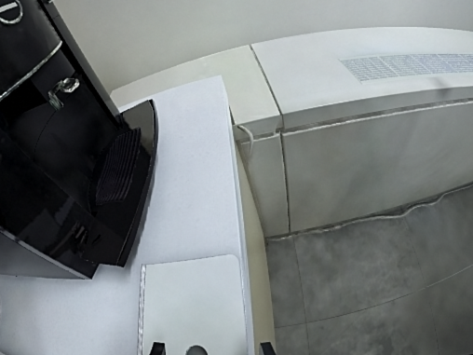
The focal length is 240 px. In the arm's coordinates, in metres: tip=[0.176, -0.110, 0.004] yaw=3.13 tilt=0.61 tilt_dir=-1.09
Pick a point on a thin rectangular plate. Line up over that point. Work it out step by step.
Thin rectangular plate: pixel (140, 347)
Spot straight below the gripper: (228, 350)
Gap right in the image ≈ -0.078 m
Gap up in the image ≈ 0.000 m
Image right, in the arm's axes = (cos(yaw), sin(yaw)) = (cos(3.13), sin(3.13)) = (-1.000, 0.012)
Image up, in the arm's axes = (-sin(yaw), cos(yaw)) = (-0.012, -1.000)
Move = gap right × image right + gap up × image up = -0.078 × (-1.000, 0.012) + 0.000 × (-0.012, -1.000) = (0.078, -0.001) m
Target = tip + move = (0.176, -0.110) + (0.078, -0.001) = (0.254, -0.111) m
Distance to move = √(0.078² + (-0.001)²) = 0.078 m
Lined up before the move (within 0.02 m)? 0.078 ≥ 0.02, so no
